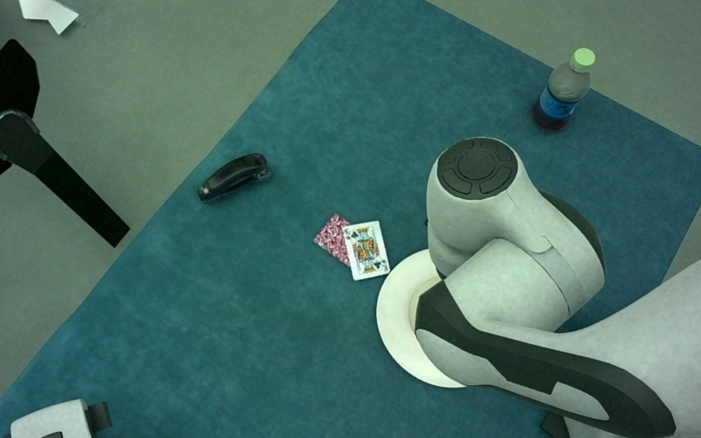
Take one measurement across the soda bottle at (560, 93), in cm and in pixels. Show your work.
Physical span: about 5.5 cm
Edges: (546, 85), (577, 103)
Span in pixels = sqrt((577 - 546)^2 + (103 - 85)^2) = 36 px
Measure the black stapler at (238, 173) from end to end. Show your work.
Physical span: about 11.4 cm
Edges: (197, 191), (266, 162)
Span in pixels = sqrt((266 - 197)^2 + (191 - 162)^2) = 75 px
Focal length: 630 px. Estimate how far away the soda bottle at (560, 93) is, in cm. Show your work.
Depth = focal length * physical span / span in pixels = 630 * 5.5 / 36 = 96.2 cm
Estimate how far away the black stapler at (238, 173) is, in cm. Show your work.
Depth = focal length * physical span / span in pixels = 630 * 11.4 / 75 = 95.8 cm
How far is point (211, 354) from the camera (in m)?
0.889
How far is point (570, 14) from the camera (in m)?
2.022
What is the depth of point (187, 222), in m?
0.962
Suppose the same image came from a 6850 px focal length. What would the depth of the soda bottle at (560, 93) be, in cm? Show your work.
Depth = focal length * physical span / span in pixels = 6850 * 5.5 / 36 = 1046.5 cm
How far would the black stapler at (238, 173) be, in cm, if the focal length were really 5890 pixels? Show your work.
Depth = focal length * physical span / span in pixels = 5890 * 11.4 / 75 = 895.3 cm
